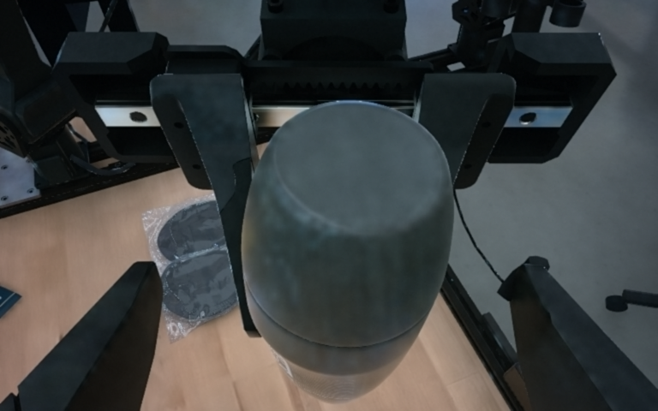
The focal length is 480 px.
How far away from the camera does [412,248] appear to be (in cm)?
7.7

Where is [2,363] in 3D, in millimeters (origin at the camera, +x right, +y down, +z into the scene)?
(-327, 159, 482)

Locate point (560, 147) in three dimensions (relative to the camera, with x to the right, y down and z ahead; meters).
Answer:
(0.090, -0.022, 0.187)

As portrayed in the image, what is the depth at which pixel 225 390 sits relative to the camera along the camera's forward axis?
46.4 cm

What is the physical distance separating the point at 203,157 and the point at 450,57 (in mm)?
693

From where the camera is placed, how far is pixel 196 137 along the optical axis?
0.483ft

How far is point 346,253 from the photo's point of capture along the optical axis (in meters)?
0.075

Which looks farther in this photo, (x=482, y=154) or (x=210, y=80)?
(x=482, y=154)

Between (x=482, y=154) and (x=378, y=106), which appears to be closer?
(x=378, y=106)

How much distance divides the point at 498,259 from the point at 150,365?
5.008 feet

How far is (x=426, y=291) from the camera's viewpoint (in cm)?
8.8

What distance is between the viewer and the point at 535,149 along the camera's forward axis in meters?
0.194

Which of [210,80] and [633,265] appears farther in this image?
[633,265]

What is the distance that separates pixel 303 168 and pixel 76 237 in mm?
580

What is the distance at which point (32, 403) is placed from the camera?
0.243ft

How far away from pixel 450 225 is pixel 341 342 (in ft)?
0.097

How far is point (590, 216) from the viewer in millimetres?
1611
